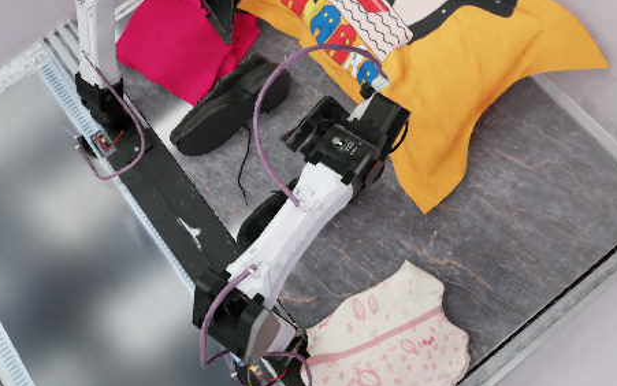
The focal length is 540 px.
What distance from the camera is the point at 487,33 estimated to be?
0.994 meters

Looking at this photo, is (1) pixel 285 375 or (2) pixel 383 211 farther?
(2) pixel 383 211

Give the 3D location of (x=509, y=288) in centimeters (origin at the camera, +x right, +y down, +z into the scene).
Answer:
(38.1, 18.0, 100.1)

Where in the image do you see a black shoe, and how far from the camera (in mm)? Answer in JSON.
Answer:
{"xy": [227, 118], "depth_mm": 1110}

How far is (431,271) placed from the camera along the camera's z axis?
1.030 meters

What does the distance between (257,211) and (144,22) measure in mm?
531

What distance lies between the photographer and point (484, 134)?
1.102 meters

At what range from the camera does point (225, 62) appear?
121.2cm

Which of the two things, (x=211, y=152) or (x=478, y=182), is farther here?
(x=211, y=152)

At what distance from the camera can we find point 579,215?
3.367 ft

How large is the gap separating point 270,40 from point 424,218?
538mm

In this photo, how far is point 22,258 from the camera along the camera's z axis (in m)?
1.148

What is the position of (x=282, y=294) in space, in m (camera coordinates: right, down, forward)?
(-0.051, 0.200, 1.053)

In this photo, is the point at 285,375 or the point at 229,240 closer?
the point at 285,375

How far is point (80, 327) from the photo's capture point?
1.085m

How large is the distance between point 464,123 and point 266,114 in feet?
1.387

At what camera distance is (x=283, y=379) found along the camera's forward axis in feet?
3.252

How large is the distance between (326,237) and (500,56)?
1.565 ft
